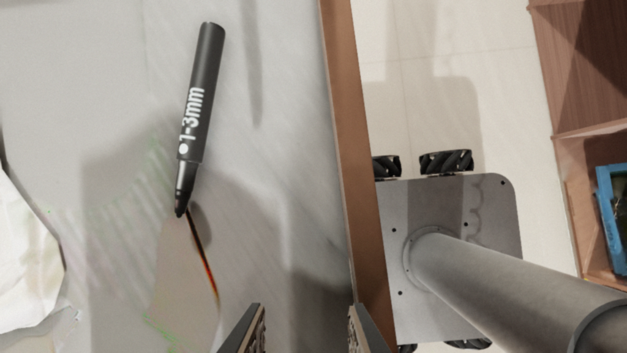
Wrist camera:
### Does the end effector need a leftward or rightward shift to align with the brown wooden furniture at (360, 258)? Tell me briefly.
Right!

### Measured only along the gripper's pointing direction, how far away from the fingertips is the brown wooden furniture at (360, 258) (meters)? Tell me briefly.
Looks like 0.033 m.

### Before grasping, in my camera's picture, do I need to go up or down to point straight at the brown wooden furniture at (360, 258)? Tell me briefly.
Up, in the image.

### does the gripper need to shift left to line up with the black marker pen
Yes

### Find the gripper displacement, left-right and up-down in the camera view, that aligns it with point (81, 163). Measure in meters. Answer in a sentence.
You'd go 0.149 m to the left and 0.083 m up.

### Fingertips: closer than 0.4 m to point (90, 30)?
Yes

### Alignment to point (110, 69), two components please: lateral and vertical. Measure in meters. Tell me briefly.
About 0.133 m to the left and 0.146 m up.

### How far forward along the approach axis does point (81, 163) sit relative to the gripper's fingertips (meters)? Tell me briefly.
0.054 m or so.

